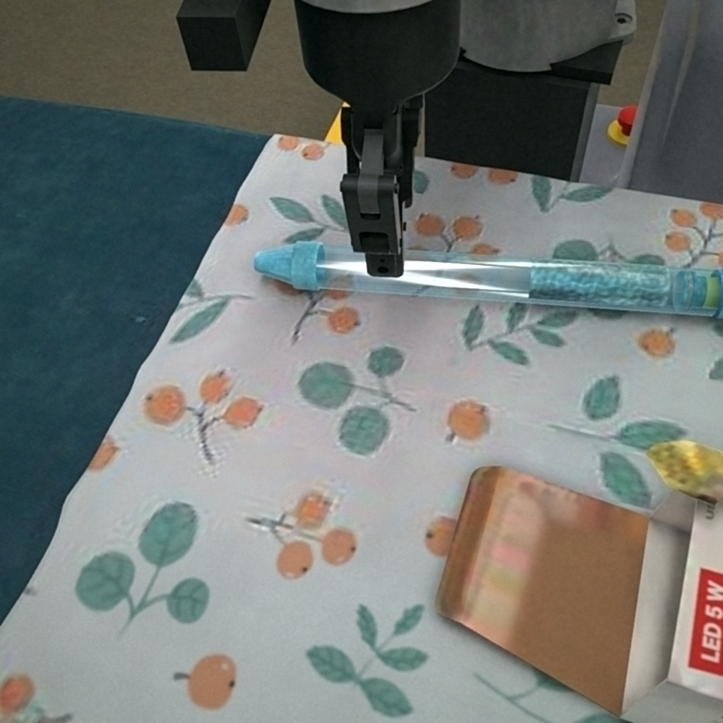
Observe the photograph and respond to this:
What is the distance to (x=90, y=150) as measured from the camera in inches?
23.94

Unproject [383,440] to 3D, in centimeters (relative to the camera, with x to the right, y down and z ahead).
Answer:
(1.3, 4.6, 43.9)

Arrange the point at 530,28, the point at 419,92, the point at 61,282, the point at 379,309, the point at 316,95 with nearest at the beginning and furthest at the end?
the point at 419,92
the point at 379,309
the point at 61,282
the point at 530,28
the point at 316,95

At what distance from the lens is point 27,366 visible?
1.603 ft

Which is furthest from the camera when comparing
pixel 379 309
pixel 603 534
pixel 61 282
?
pixel 61 282

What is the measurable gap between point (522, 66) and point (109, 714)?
1.795 ft

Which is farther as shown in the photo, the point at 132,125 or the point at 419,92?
the point at 132,125

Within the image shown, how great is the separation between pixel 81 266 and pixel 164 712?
31.2cm

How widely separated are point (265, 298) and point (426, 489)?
17.5 centimetres

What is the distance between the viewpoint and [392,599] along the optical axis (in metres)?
0.386

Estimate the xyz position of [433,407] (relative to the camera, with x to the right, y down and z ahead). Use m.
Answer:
(0.043, 0.027, 0.449)

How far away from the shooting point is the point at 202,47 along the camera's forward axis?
0.318 m

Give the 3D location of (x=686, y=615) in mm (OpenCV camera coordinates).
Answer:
(127, 99, 293)

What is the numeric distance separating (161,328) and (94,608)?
0.184 metres

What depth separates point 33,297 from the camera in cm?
52.2

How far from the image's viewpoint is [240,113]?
1.754 metres

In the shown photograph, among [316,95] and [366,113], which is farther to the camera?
[316,95]

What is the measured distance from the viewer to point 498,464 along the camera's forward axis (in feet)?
1.393

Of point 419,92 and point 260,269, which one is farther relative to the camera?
point 260,269

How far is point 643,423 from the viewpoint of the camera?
43.3 centimetres

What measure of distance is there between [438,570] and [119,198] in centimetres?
37.1

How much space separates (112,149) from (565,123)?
37.8 cm

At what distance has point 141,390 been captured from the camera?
0.471 m
